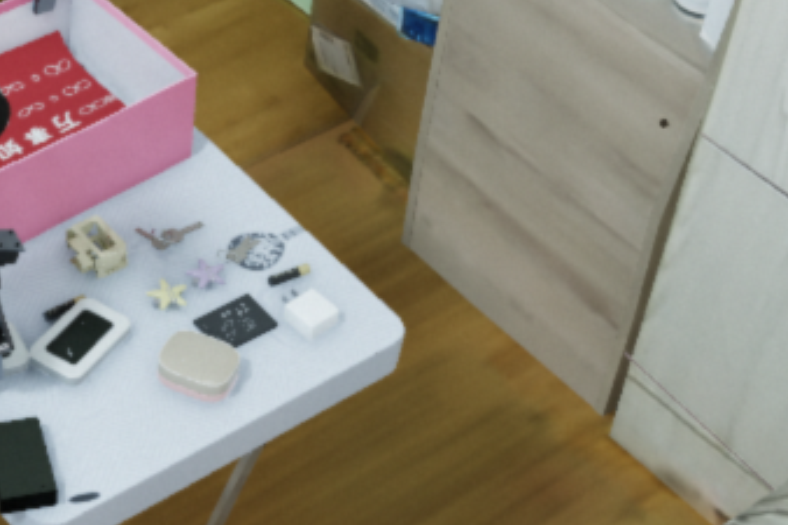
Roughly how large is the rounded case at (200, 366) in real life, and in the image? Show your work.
True size: about 7.5 cm
Edge pixels: (158, 352), (237, 379)
Apparent size = sqrt((237 - 158)^2 + (379 - 352)^2) = 83 px
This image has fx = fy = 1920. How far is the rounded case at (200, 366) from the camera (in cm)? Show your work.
Distance from the camera = focal length * true size / apparent size = 1920 * 7.5 / 83 = 173.5 cm
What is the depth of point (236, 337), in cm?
177.4
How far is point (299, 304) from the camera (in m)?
1.79
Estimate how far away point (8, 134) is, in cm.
190.6
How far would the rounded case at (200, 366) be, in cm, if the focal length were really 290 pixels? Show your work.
Distance from the camera = focal length * true size / apparent size = 290 * 7.5 / 83 = 26.2 cm
